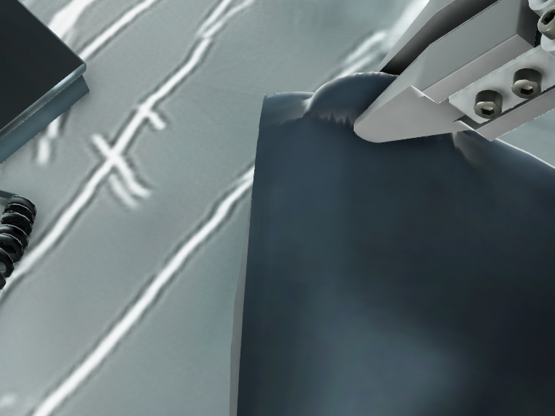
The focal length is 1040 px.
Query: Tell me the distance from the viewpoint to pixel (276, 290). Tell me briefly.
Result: About 254 millimeters from the camera.
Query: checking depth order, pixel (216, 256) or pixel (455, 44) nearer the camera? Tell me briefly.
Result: Going with pixel (455, 44).
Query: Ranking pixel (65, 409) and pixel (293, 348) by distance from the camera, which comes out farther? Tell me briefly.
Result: The more distant is pixel (65, 409).
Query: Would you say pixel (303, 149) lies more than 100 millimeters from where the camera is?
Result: Yes.
